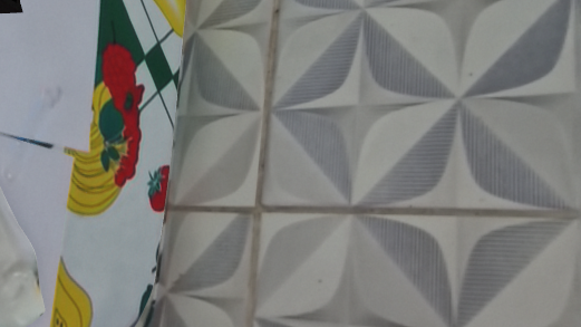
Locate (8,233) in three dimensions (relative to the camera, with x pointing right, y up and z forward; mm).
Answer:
(-190, -47, 411)

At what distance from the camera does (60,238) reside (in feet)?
1.542

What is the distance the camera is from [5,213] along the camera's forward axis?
1.344ft

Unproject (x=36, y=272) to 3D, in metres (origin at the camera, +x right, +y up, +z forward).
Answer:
(-0.182, -0.078, 0.437)

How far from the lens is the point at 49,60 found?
0.463 meters

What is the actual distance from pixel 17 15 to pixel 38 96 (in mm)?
59

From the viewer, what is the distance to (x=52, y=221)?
46.3 cm

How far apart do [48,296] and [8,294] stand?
0.045 m

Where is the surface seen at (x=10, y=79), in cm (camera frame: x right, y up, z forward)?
(-19.7, 5.9, 43.0)

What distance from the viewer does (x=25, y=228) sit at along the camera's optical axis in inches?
17.28

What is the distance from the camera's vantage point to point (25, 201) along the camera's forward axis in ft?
1.442

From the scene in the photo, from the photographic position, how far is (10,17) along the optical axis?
43.1cm

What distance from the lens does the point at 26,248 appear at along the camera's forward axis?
0.426 metres

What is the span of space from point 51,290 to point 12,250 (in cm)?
6.0

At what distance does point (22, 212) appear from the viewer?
1.435ft

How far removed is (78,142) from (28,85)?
0.064 metres
